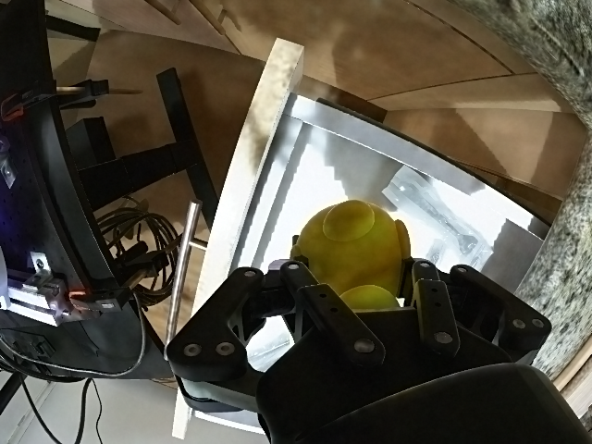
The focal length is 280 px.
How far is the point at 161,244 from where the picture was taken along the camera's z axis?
0.469 m

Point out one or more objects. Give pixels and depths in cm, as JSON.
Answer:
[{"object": "cord", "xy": [90, 371], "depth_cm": 29.9}, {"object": "plastic wrapped cutlery", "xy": [418, 199], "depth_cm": 26.0}]

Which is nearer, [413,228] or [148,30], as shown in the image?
[413,228]

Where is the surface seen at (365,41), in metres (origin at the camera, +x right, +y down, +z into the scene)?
(0.096, -0.247, 0.326)

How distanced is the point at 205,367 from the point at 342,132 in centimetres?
17.2

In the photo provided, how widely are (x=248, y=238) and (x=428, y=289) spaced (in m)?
0.152

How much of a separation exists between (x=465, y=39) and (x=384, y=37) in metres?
0.119

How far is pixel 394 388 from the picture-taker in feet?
0.206

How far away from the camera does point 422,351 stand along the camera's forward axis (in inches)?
2.85

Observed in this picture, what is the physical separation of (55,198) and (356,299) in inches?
13.41

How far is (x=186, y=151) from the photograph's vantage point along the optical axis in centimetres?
76.6

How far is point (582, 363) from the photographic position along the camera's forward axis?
7.51 inches

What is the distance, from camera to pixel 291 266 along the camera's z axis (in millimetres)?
122

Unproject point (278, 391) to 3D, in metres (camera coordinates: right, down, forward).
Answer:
(-0.004, 0.043, 0.063)

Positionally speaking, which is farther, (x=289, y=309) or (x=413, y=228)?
(x=413, y=228)

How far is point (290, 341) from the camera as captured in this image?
0.285 m

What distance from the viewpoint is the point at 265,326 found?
318 mm

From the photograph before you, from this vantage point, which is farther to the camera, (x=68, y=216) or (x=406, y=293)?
(x=68, y=216)
